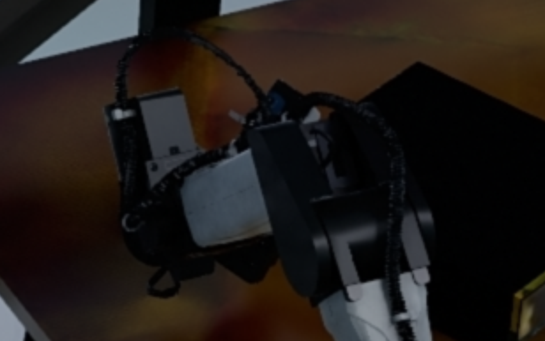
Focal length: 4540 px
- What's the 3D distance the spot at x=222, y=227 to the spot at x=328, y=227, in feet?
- Roughly 0.7 feet in a straight line.
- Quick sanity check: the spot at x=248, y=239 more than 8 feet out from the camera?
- yes
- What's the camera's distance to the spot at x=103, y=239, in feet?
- It's roughly 11.7 feet from the lens.
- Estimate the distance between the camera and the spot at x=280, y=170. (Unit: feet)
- It's roughly 10.1 feet from the lens.
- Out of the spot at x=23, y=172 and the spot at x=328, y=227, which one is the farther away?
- The more distant is the spot at x=23, y=172.
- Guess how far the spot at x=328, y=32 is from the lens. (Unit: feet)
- Close to 12.6 feet.
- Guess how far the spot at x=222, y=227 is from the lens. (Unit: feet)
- 10.6 feet, roughly.
